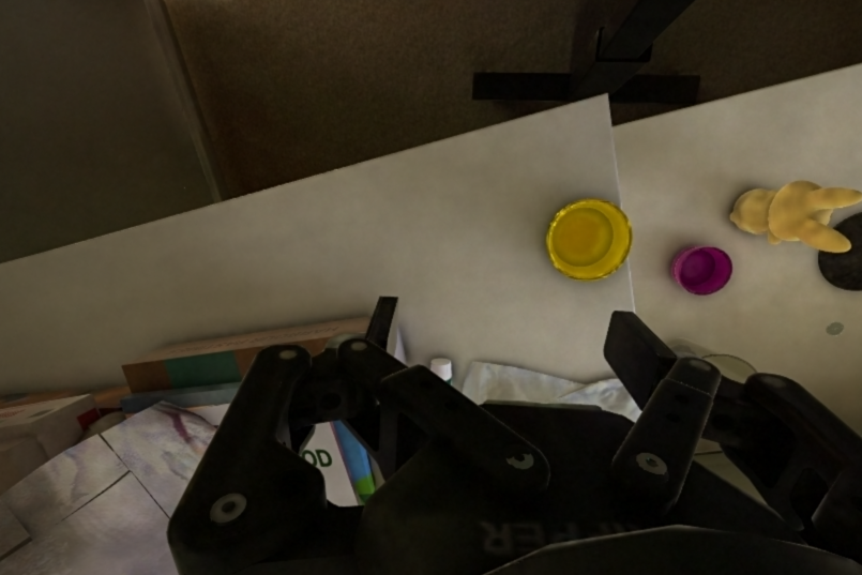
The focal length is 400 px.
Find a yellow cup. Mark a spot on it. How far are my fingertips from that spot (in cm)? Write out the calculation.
Where the fingertips would meet: pixel (499, 312), depth ~ 17.5 cm
Yellow cup: pixel (572, 246), depth ~ 32.0 cm
Forward = object depth - fingertip depth = 32.0 - 17.5 = 14.5 cm
Right of the fingertips ~ 7.9 cm
Down from the fingertips ~ -5.0 cm
Total distance = sqrt(forward**2 + right**2 + down**2) = sqrt(14.5**2 + 7.9**2 + (-5.0)**2) = 17.3 cm
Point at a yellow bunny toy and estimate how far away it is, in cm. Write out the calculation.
Location: (802, 213)
Edges: (792, 240), (800, 180)
Size in pixels = sqrt((800 - 792)**2 + (240 - 180)**2) = 61 px
True size ~ 6.0 cm
Depth = focal length * true size / size in pixels = 400 * 6.0 / 61 = 39.3 cm
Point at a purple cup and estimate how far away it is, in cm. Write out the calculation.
Location: (693, 271)
Edges: (701, 247), (701, 295)
Size in pixels = 295 - 247 = 48 px
True size ~ 6.2 cm
Depth = focal length * true size / size in pixels = 400 * 6.2 / 48 = 51.7 cm
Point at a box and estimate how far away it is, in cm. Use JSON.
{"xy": [64, 423], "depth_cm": 34.8}
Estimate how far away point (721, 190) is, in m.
0.487
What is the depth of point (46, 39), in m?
0.965
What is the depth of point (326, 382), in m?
0.110
